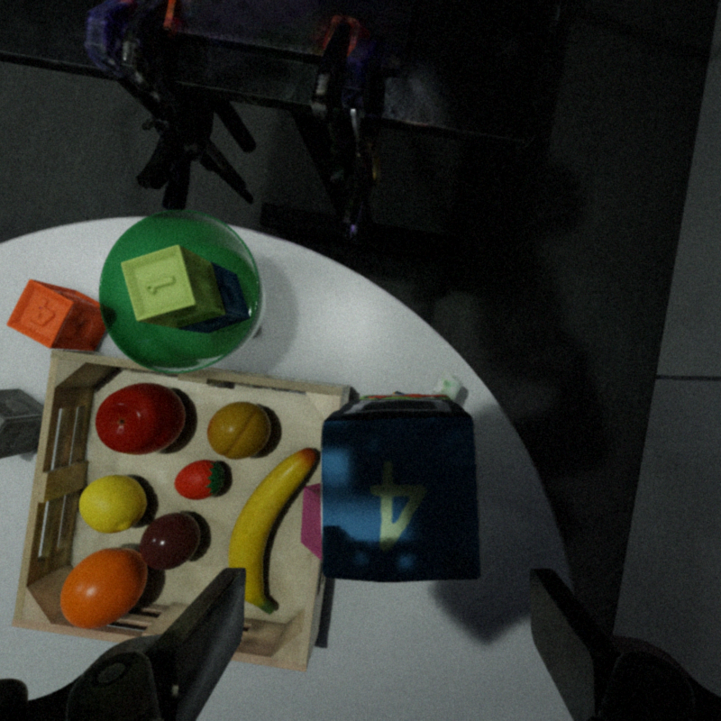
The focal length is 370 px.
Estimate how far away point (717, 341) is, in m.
0.913
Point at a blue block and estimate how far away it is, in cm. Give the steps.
Location: (371, 527)
Opposite edges: (398, 399), (402, 582)
Apparent size = sqrt((402 - 398)**2 + (582 - 399)**2) = 183 px
Actual size ~ 9.3 cm
Depth = focal length * actual size / apparent size = 370 * 9.3 / 183 = 18.8 cm
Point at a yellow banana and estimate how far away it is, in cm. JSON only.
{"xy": [266, 493], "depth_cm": 38.0}
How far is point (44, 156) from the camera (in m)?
1.196
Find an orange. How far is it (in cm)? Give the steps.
Location: (89, 603)
Opposite edges: (79, 562), (128, 611)
Apparent size = sqrt((128 - 79)**2 + (611 - 562)**2) = 69 px
Actual size ~ 6.9 cm
Depth = focal length * actual size / apparent size = 370 * 6.9 / 69 = 37.0 cm
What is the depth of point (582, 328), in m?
1.136
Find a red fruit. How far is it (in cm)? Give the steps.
Location: (134, 427)
Opposite edges: (140, 383), (140, 455)
Apparent size = 455 - 383 = 72 px
Actual size ~ 7.3 cm
Depth = focal length * actual size / apparent size = 370 * 7.3 / 72 = 37.5 cm
